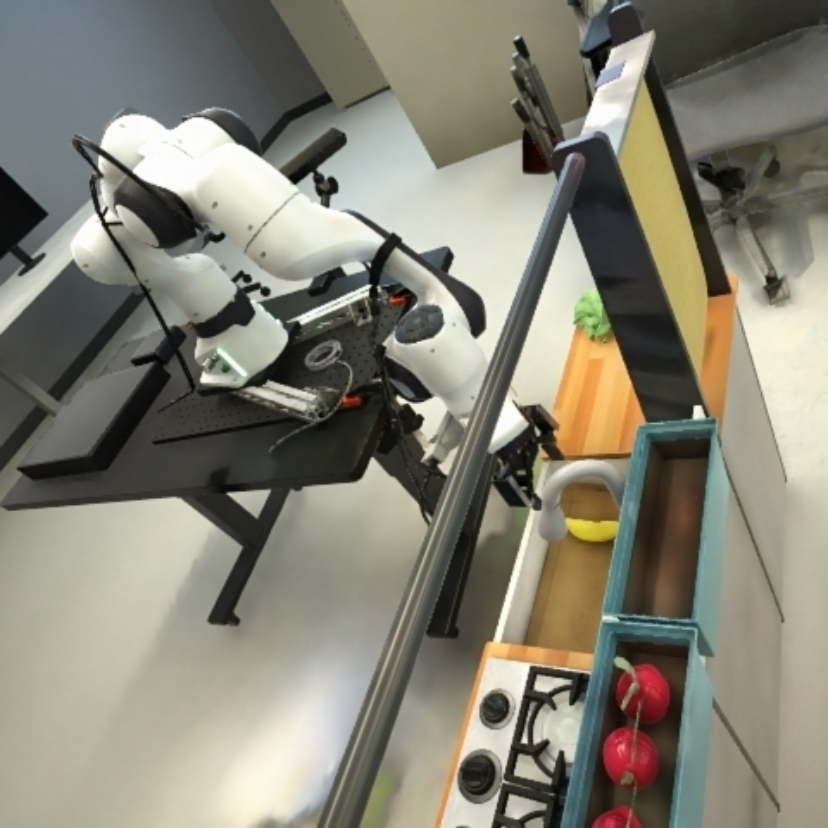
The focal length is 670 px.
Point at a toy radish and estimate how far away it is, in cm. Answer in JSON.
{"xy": [635, 777], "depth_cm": 59.5}
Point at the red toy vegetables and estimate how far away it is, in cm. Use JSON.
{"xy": [649, 690], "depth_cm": 63.2}
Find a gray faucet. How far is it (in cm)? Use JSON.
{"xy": [554, 518], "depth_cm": 82.5}
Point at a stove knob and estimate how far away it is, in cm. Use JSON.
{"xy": [473, 775], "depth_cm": 79.9}
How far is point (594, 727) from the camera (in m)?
0.646
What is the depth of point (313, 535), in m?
2.193
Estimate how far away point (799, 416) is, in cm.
159.9
